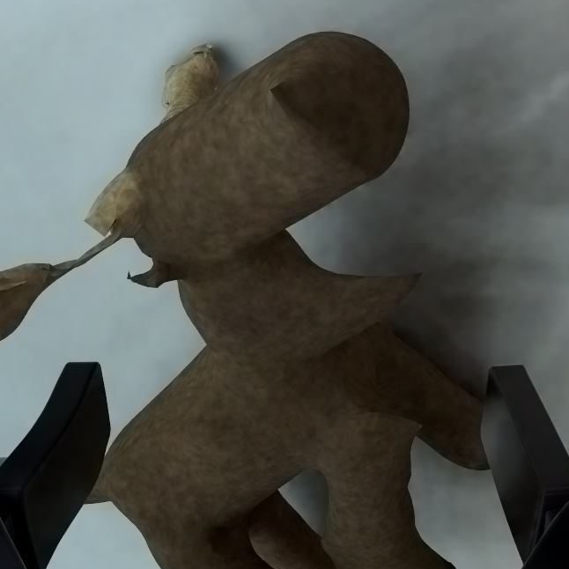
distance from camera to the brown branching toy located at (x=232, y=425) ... 6.9 inches
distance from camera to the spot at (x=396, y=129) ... 4.6 inches
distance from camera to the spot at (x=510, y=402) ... 5.2 inches
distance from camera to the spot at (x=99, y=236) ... 8.8 inches
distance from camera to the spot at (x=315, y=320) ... 6.1 inches
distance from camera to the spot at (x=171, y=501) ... 7.6 inches
